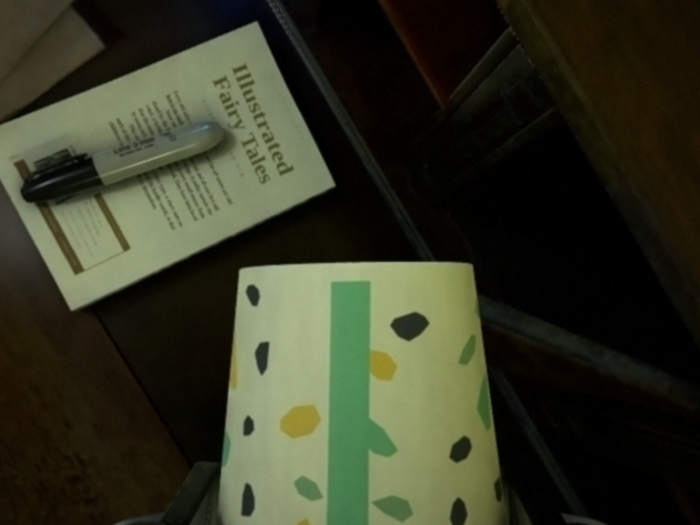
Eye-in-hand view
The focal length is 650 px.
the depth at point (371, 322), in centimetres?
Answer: 13.5 centimetres
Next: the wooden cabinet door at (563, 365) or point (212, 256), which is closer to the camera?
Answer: the wooden cabinet door at (563, 365)
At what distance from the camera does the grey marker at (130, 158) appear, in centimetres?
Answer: 42.6 centimetres
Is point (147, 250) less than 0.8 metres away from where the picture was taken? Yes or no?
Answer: yes
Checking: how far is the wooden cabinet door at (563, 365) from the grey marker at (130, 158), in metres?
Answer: 0.297 metres
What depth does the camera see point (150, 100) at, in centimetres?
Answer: 44.5 centimetres
